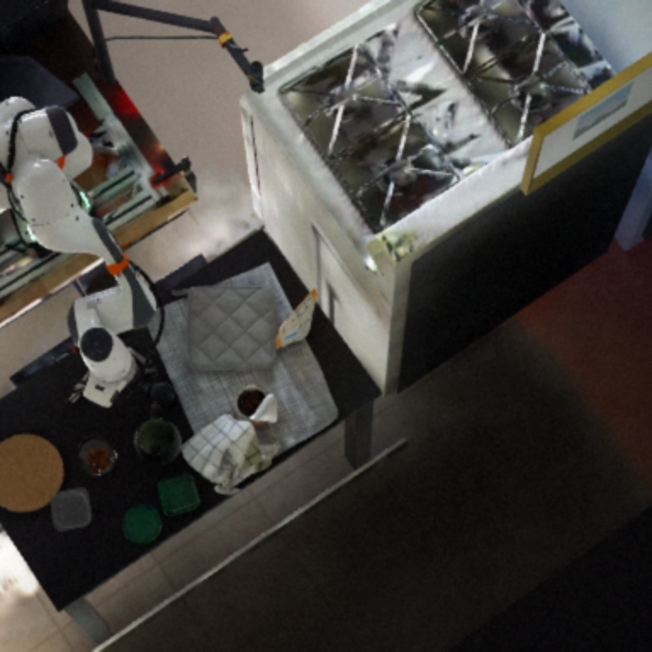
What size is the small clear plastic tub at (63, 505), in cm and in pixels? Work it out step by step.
Actual size ≈ 9.3 cm
Opposite edges: (51, 512), (91, 506)
Size in pixels = √((91 − 51)² + (512 − 506)²) = 40 px
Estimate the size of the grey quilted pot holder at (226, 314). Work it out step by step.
Actual size ≈ 21.1 cm
Opposite edges: (187, 328), (276, 328)
Size in pixels = 276 − 187 = 89 px
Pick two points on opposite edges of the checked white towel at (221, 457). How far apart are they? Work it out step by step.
Actual size ≈ 16.1 cm
Opposite edges: (201, 475), (254, 431)
Size in pixels = √((254 − 201)² + (475 − 431)²) = 69 px
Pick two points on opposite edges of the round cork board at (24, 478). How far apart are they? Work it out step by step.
Actual size ≈ 18.2 cm
Opposite edges: (24, 434), (24, 512)
Size in pixels = 512 − 434 = 78 px
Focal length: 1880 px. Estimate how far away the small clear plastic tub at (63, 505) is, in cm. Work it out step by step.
Distance from the camera = focal length × actual size ÷ size in pixels = 1880 × 9.3 ÷ 40 = 437.1 cm
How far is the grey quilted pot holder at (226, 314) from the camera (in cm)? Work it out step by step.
Distance from the camera = focal length × actual size ÷ size in pixels = 1880 × 21.1 ÷ 89 = 445.7 cm
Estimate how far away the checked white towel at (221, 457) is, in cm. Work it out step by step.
Distance from the camera = focal length × actual size ÷ size in pixels = 1880 × 16.1 ÷ 69 = 438.7 cm
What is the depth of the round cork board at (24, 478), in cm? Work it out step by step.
Distance from the camera = focal length × actual size ÷ size in pixels = 1880 × 18.2 ÷ 78 = 438.7 cm
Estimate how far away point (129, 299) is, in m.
3.912
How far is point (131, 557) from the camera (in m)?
4.305
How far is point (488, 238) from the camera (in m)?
4.296
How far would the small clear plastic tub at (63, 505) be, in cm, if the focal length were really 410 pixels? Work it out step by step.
Distance from the camera = focal length × actual size ÷ size in pixels = 410 × 9.3 ÷ 40 = 95.3 cm
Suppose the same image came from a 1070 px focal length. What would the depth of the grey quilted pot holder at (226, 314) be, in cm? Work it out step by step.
Distance from the camera = focal length × actual size ÷ size in pixels = 1070 × 21.1 ÷ 89 = 253.7 cm
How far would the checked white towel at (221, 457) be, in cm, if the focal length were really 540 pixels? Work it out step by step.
Distance from the camera = focal length × actual size ÷ size in pixels = 540 × 16.1 ÷ 69 = 126.0 cm
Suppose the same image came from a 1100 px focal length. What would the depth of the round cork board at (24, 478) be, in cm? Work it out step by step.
Distance from the camera = focal length × actual size ÷ size in pixels = 1100 × 18.2 ÷ 78 = 256.7 cm
